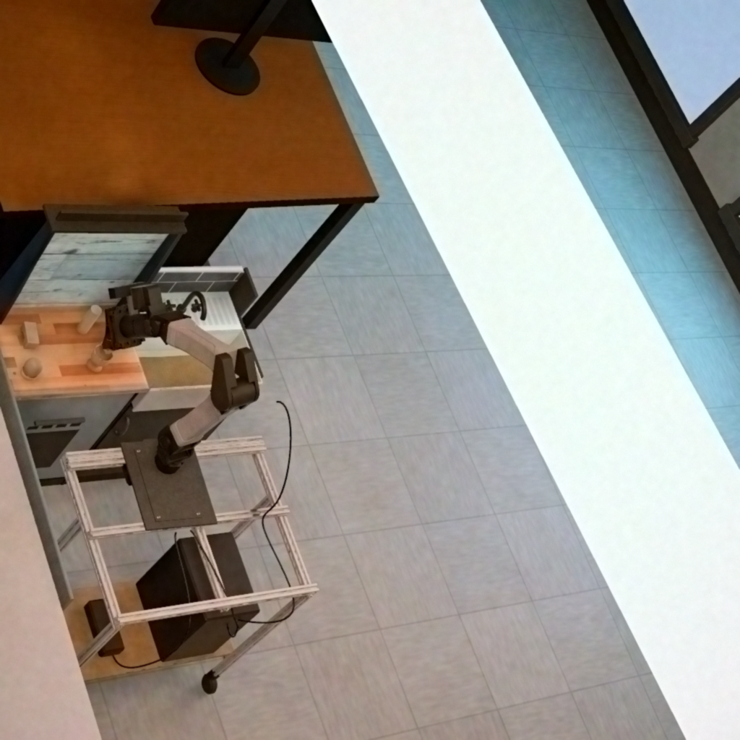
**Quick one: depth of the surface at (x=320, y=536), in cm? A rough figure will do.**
474

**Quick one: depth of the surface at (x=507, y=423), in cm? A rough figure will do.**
543

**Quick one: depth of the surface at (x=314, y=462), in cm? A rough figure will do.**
488

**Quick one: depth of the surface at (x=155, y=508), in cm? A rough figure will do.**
372

